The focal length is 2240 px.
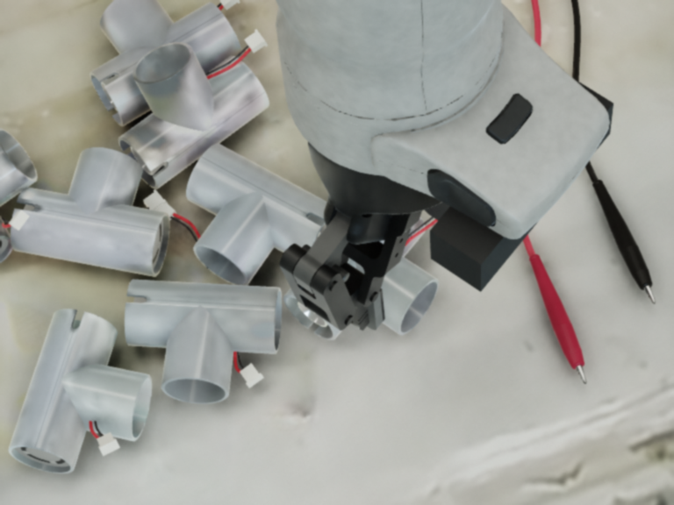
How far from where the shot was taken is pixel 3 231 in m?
1.11

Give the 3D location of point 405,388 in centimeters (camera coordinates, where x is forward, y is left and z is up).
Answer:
(109.1, -3.4, -6.6)

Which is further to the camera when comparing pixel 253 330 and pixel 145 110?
pixel 145 110

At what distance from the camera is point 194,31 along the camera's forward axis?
1.15 meters

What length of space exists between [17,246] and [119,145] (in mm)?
76

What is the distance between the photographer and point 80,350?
1.07 meters

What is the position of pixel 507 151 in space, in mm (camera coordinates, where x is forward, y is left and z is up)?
(863, -66, 39)

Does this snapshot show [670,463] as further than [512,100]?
Yes

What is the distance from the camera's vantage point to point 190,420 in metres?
1.09

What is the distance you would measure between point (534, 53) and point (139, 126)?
12.11 inches

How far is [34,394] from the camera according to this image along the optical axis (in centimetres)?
106.6

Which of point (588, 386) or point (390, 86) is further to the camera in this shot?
point (588, 386)

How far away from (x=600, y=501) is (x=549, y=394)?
0.06 m

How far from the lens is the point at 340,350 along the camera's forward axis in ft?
3.61

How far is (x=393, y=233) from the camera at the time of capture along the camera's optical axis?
97.3 cm

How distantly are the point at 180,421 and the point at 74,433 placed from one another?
56 mm

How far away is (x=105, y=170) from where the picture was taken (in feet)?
3.66
